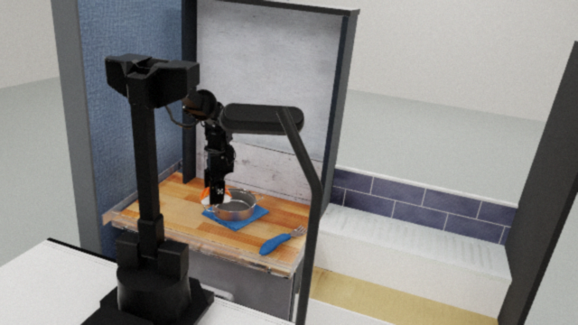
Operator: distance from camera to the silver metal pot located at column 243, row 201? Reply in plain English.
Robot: The camera is separated from the silver metal pot located at column 243, row 201 by 98.6 centimetres.
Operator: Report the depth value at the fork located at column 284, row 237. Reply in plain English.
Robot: The estimated depth of the fork located at column 284, row 237 from the camera is 86.0 centimetres.
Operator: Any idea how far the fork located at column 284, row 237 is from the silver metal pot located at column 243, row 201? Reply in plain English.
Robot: From the fork located at column 284, row 237 to the silver metal pot located at column 243, row 201 it is 17.0 centimetres.
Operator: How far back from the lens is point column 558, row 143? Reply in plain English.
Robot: Judging by eye, point column 558, row 143 is 73.3 centimetres from the camera.
